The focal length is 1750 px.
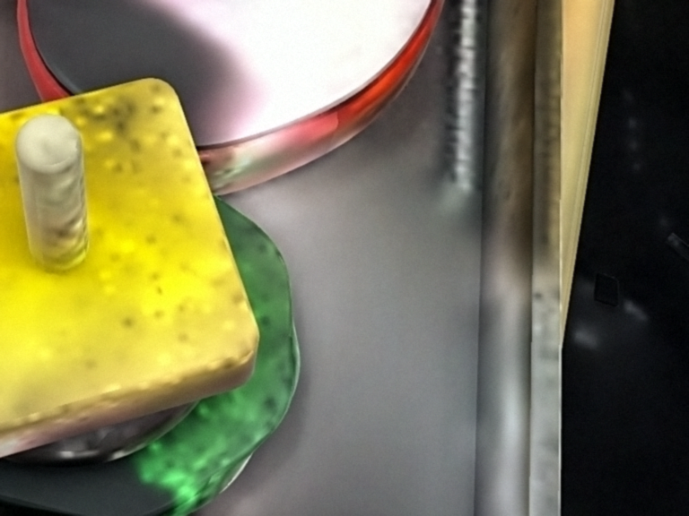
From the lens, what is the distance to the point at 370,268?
42.0 cm

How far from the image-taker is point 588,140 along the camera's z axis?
0.44 m

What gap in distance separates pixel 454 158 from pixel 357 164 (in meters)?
0.02

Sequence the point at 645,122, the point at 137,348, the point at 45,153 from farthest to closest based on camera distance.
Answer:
the point at 645,122 > the point at 137,348 > the point at 45,153

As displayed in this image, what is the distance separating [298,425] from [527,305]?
5.9 centimetres

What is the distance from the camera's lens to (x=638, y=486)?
1.15 m

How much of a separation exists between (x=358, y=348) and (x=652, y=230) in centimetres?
85.1

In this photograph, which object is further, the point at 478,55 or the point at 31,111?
the point at 478,55

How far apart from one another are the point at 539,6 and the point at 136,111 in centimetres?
11.4

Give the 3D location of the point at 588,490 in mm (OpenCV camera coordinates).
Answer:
(160, 153, 1149)

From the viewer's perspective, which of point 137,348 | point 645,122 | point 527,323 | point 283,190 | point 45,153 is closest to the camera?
point 45,153

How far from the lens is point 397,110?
0.44 meters

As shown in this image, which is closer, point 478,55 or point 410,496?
point 410,496

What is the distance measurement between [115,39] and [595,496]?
0.80 meters

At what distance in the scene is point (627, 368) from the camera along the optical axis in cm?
118.8

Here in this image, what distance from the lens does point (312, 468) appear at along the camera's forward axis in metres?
0.40

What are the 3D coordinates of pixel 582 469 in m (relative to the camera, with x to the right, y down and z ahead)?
(0.157, 0.140, 1.154)

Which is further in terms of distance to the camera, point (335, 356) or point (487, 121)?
point (487, 121)

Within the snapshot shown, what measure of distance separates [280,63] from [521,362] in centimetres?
8.8

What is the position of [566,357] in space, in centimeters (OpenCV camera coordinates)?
(15.1, 6.8, 118.7)

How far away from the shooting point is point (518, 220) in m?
0.41

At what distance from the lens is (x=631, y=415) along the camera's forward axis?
46.20 inches

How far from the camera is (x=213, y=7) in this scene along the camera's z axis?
40.8 cm
